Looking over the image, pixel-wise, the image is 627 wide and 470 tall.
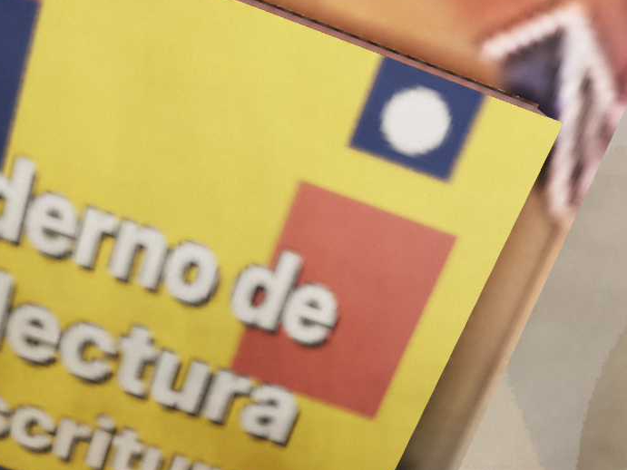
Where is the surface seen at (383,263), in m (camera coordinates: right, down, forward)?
(0.009, 0.004, 0.094)

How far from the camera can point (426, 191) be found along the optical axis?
0.09 metres

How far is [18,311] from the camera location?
10.0cm

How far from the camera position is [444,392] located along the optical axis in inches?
4.56

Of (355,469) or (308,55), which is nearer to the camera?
(308,55)

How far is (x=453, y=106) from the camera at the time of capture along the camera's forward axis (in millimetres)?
86

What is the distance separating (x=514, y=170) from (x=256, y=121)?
1.29 inches

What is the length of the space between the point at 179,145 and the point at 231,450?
46 millimetres

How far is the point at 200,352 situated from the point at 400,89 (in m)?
0.04

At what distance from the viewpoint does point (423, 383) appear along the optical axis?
0.10 meters

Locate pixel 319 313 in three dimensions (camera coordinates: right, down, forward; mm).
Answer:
(1, 10, 97)

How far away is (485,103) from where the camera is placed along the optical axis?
0.09 meters

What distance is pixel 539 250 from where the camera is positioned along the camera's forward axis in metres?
0.11

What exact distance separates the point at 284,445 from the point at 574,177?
0.06 m

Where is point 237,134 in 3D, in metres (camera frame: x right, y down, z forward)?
(-0.009, -0.013, 0.089)

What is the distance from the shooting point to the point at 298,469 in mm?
107

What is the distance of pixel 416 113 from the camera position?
87 mm

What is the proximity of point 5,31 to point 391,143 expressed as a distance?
0.160 feet

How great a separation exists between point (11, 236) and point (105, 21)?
0.03m
